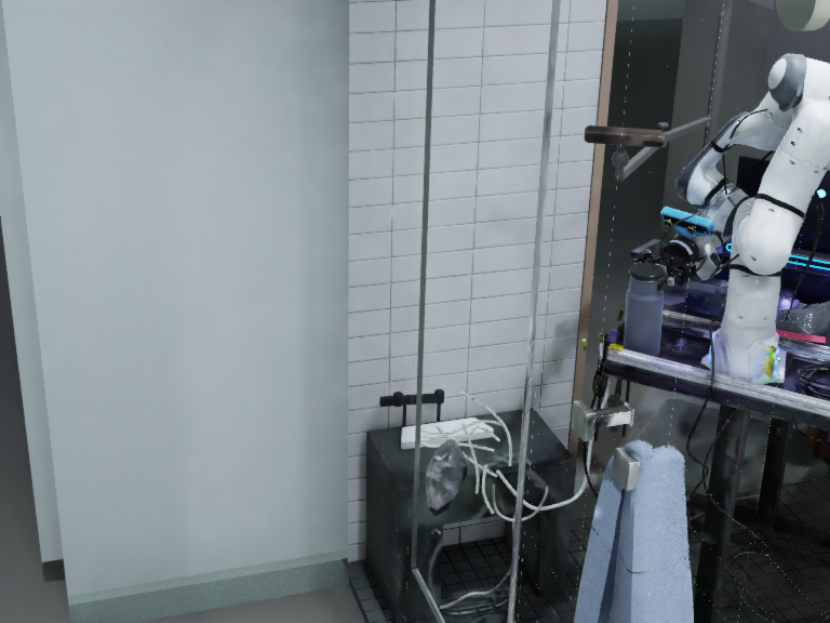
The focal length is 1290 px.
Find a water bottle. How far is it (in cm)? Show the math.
Pixel: (650, 307)
Endpoints: (625, 308), (662, 310)
Span in pixels = sqrt((662 - 625)^2 + (310 - 308)^2) = 37 px
Physical span ≈ 8.2 cm
Distance from the camera = focal length * physical span / span in pixels = 1290 * 8.2 / 37 = 285.9 cm
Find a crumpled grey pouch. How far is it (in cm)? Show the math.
Pixel: (438, 492)
Endpoints: (426, 468), (461, 486)
Span in pixels = sqrt((461 - 426)^2 + (486 - 468)^2) = 39 px
Physical span ≈ 10.1 cm
Distance from the camera = focal length * physical span / span in pixels = 1290 * 10.1 / 39 = 334.1 cm
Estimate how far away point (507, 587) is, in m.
3.679
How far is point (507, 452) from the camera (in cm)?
350.9
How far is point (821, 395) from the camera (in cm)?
281.4
